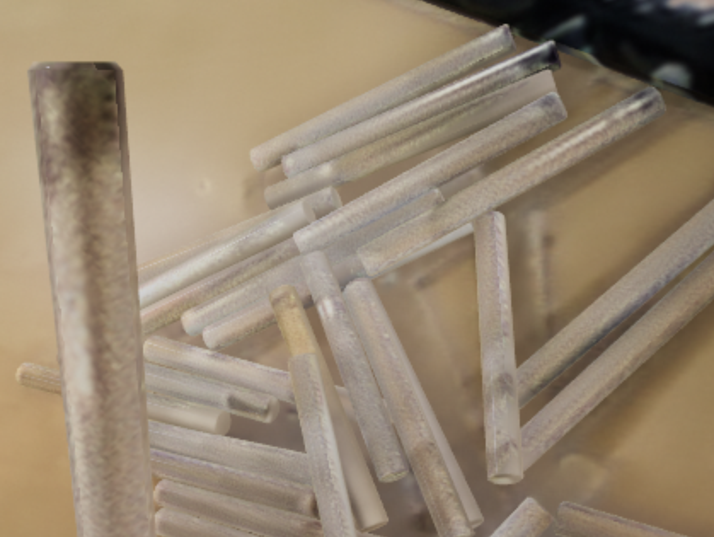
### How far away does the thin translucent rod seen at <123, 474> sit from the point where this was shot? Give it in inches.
about 2.7in

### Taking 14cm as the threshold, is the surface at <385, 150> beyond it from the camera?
yes

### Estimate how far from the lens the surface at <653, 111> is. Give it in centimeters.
about 19.2cm

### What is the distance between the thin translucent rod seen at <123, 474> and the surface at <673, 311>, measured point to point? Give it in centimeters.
about 13.2cm

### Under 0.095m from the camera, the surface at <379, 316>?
no

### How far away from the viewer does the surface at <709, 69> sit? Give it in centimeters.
about 19.1cm

